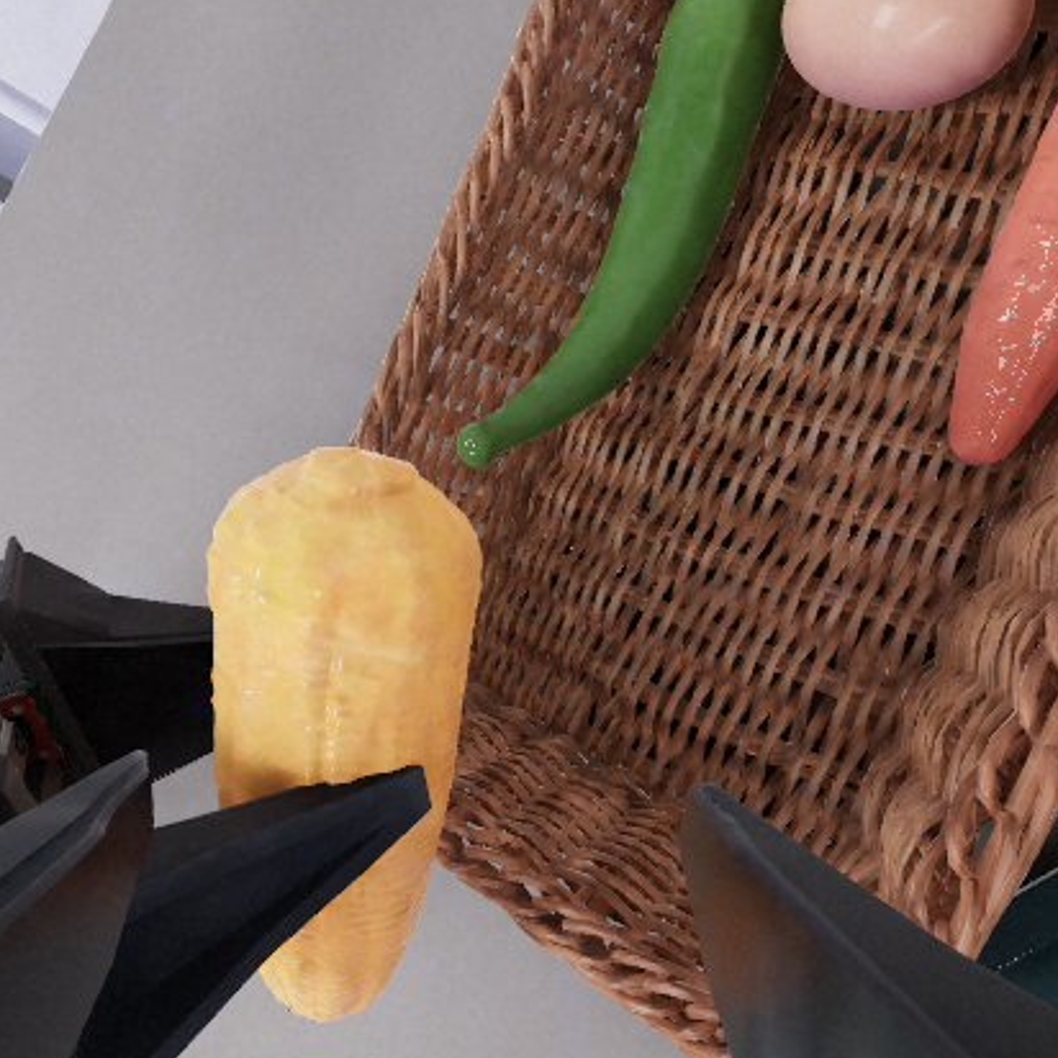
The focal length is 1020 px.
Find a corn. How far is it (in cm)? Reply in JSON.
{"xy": [383, 589], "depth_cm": 15.6}
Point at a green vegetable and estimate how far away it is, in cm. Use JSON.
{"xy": [710, 111], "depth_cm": 27.6}
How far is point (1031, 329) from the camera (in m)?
0.217
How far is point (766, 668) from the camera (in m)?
0.263
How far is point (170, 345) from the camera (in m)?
0.488
